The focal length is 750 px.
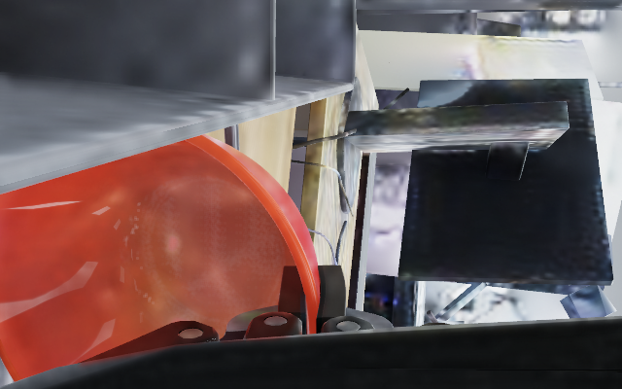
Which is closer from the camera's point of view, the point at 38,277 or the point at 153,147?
the point at 153,147

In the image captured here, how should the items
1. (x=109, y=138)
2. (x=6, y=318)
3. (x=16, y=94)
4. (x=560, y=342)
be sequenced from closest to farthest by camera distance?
(x=560, y=342) < (x=109, y=138) < (x=16, y=94) < (x=6, y=318)

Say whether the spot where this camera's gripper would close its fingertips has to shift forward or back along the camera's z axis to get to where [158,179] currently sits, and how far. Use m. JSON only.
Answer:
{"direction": "forward", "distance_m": 0.034}

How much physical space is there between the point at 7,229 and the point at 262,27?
0.12 m

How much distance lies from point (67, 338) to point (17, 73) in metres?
0.11

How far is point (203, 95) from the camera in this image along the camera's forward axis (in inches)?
5.72

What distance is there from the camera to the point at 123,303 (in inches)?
10.12

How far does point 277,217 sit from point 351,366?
15.6cm

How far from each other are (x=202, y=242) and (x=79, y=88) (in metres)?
0.12

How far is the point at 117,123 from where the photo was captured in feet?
0.30

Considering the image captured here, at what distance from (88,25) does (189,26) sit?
0.86 inches

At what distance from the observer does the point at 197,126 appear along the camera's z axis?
4.12 inches

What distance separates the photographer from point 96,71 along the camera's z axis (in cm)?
15.6

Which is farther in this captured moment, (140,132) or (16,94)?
(16,94)

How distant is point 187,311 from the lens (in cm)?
26.0

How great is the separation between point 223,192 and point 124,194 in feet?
0.11

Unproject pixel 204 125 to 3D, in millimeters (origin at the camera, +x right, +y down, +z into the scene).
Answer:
(-15, -10, 107)

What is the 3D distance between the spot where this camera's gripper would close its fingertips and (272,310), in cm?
3.0

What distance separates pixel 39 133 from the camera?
3.10 inches

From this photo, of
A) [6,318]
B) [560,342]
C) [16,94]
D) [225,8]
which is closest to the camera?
[560,342]

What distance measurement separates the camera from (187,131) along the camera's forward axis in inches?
3.96

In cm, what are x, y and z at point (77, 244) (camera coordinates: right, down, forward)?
(-7.7, 1.6, 24.6)

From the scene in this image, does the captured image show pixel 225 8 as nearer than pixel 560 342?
No

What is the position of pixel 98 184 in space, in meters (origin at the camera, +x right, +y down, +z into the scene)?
(-0.068, -0.003, 0.239)

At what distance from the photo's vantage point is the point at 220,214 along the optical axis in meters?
0.25

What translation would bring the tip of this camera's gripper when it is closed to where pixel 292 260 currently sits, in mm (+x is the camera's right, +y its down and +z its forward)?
(-6, -9, 26)
